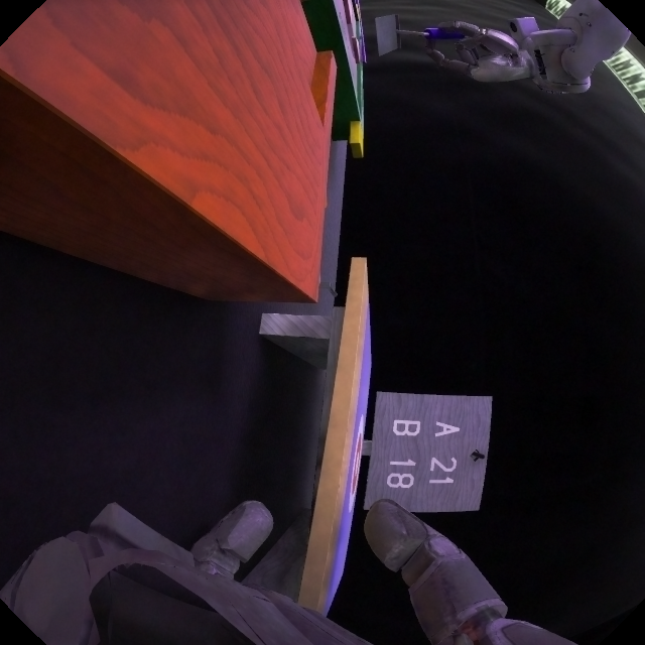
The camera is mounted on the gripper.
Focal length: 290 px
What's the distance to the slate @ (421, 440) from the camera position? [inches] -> approximately 9.6 in
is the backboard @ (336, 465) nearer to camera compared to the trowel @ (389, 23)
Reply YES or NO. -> YES
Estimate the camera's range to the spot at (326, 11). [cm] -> approximately 12.5 cm
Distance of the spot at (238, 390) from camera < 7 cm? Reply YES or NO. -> NO
